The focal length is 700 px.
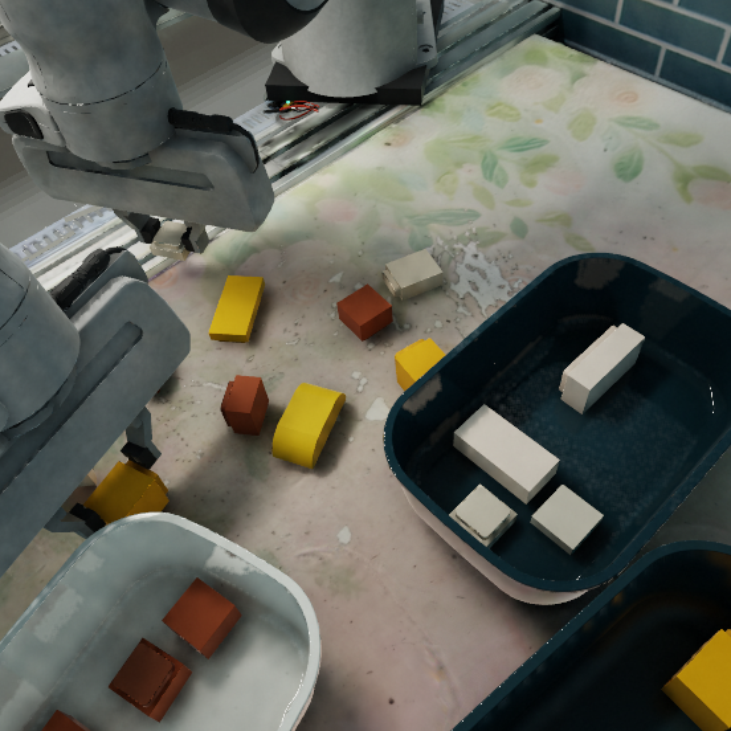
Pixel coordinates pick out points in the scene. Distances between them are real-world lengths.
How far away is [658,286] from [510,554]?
0.215m

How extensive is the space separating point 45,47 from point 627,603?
1.544 feet

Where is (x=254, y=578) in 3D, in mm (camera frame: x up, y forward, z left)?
(-125, 409, 65)

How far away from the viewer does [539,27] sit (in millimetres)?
828

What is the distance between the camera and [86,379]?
39.9 cm

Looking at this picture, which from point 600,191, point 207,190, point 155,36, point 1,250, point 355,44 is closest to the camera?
point 1,250

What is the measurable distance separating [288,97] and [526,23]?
0.310 meters

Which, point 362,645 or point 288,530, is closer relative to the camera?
point 362,645

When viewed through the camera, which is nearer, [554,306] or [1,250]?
[1,250]

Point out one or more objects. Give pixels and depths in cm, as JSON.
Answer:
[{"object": "long white toy brick", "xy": [526, 469], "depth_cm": 45.5}, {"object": "reddish brown toy brick", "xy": [188, 617], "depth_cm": 41.4}, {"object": "yellow toy brick", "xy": [711, 680], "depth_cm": 36.6}]

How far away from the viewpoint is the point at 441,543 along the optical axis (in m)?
0.457

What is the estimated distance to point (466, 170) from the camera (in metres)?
0.677

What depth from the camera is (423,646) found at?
41.9cm

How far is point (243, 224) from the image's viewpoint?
527 millimetres

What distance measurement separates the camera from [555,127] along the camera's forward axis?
70.4 centimetres

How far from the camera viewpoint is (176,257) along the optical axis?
0.593 meters

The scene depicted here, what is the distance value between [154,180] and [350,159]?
0.241 metres

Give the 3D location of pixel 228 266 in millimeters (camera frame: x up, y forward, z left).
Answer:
(89, 625, 123)
